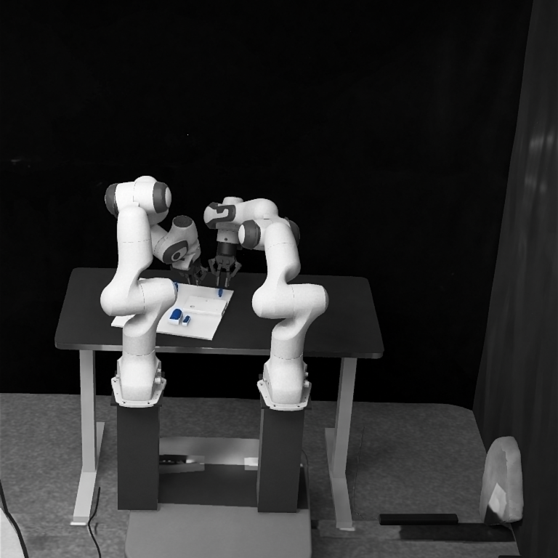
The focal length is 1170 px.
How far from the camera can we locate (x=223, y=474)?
14.380 ft

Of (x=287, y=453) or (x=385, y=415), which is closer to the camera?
(x=287, y=453)

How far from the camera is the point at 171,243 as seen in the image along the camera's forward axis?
4.158 metres

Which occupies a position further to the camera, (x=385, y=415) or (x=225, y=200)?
(x=385, y=415)

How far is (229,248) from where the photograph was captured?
4.519 m

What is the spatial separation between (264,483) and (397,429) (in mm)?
1248

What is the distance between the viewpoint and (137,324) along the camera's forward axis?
3.862 meters

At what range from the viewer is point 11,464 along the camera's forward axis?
4.851 metres

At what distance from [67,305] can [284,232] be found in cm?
99.1

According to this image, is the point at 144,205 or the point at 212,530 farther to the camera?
the point at 212,530

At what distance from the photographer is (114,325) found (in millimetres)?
4319

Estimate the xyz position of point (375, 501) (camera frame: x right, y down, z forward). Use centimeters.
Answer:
(39.7, 91.1, 477.2)

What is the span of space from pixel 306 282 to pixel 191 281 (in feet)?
1.712

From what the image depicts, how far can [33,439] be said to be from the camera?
501.1 cm

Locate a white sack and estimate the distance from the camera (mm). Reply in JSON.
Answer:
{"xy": [503, 485], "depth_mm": 4544}

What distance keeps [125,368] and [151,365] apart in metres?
0.087

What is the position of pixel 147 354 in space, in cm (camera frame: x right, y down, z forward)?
(-44.0, 25.3, 389.3)

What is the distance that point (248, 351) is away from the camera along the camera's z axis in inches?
166.93
